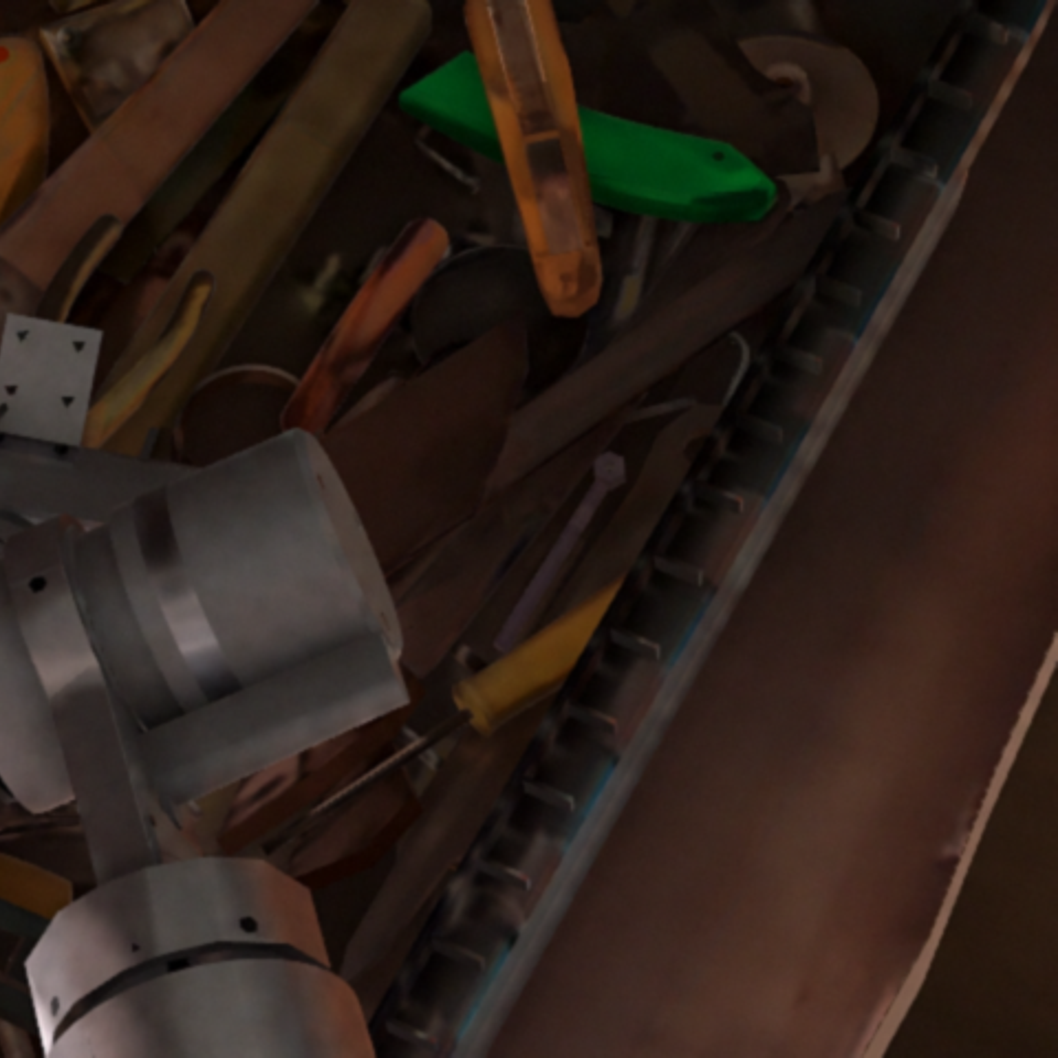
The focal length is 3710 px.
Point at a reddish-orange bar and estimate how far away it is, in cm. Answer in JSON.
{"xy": [331, 380], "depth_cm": 119.7}
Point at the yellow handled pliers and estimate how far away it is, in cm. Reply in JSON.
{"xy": [159, 364], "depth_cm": 119.0}
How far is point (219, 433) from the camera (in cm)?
120.4
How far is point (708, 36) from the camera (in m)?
1.25
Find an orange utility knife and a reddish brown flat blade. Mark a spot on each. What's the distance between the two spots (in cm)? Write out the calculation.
Orange utility knife: pixel (499, 45), depth ≈ 124.5 cm
Reddish brown flat blade: pixel (422, 444), depth ≈ 116.1 cm
Gap across the image ≈ 13.9 cm
Depth gap = 124.5 - 116.1 = 8.4 cm
Total distance = √(gap across the image² + depth gap²) = √(13.9² + 8.4²) = 16.2 cm
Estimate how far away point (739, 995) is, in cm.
111.0
